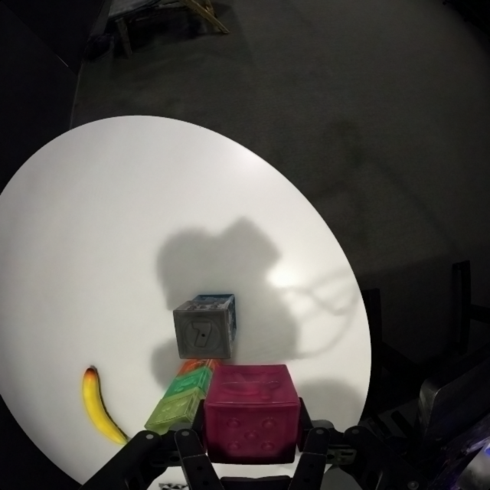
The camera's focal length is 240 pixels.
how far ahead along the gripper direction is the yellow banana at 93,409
16.5 cm.
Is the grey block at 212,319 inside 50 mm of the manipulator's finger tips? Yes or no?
No.
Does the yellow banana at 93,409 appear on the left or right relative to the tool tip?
Left.
